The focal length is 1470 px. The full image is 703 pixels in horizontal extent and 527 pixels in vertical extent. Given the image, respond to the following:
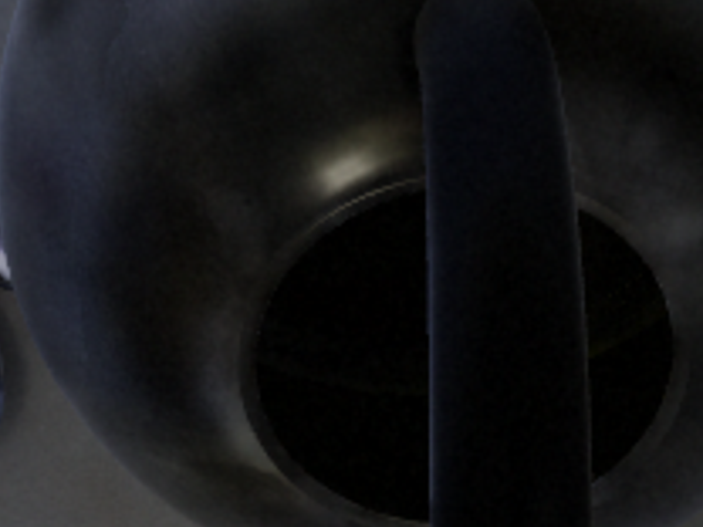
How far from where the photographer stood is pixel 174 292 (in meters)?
0.249

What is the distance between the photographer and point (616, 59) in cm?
23.1

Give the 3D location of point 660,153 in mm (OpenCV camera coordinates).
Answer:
(50, -18, 234)

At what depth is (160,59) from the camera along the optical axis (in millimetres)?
242

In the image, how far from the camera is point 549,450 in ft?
0.496

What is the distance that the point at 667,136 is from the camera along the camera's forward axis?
0.234 metres

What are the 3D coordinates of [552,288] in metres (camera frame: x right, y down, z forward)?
(0.022, 0.003, 0.157)

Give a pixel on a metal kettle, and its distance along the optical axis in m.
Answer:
[589,28], 0.230 m

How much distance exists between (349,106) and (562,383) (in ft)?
0.292

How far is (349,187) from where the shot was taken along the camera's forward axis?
23.3 cm

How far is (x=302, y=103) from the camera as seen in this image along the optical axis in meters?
0.233

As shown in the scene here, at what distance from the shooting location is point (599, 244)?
1.273ft

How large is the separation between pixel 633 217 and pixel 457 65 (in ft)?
0.231
